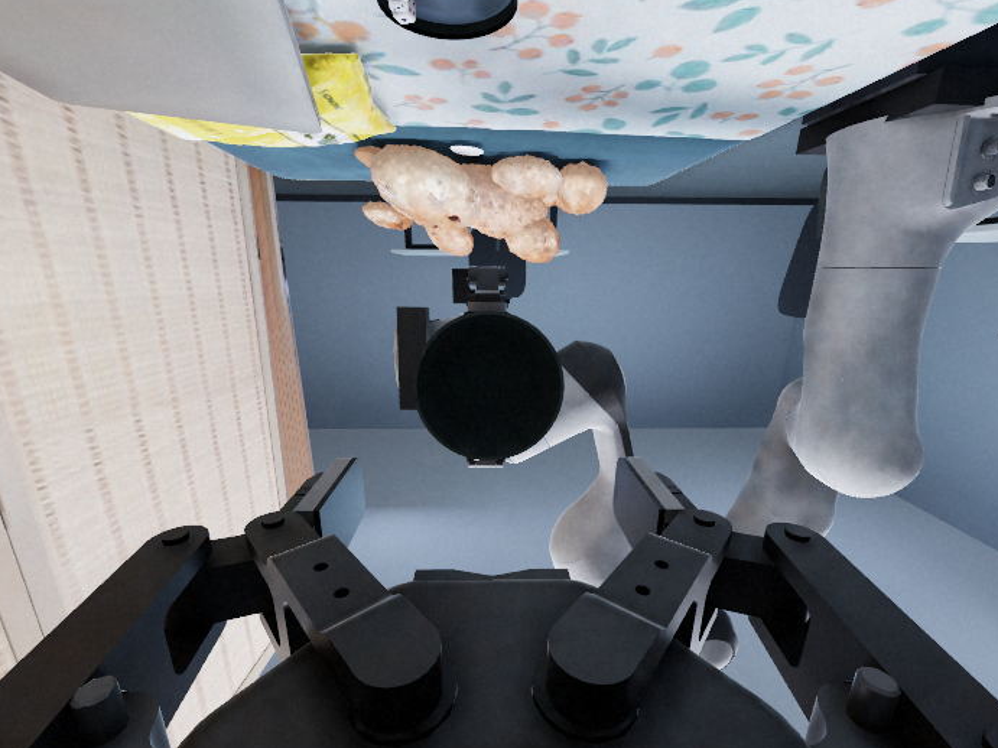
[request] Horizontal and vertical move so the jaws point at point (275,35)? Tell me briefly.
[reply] Move the gripper 11.4cm left and 19.1cm up.
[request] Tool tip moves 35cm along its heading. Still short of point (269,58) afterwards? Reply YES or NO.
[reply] NO.
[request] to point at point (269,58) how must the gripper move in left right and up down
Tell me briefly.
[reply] Go 13.0cm left and 19.2cm up.
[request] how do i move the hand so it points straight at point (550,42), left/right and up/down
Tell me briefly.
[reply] Move 4.9cm right and 23.7cm up to align with point (550,42).
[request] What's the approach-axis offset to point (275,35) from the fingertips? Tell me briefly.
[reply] Point (275,35) is 14.7cm ahead.
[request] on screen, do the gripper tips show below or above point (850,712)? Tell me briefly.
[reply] In the photo, the gripper tips are above point (850,712).
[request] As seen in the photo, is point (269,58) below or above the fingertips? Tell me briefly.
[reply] In the photo, point (269,58) is above the fingertips.
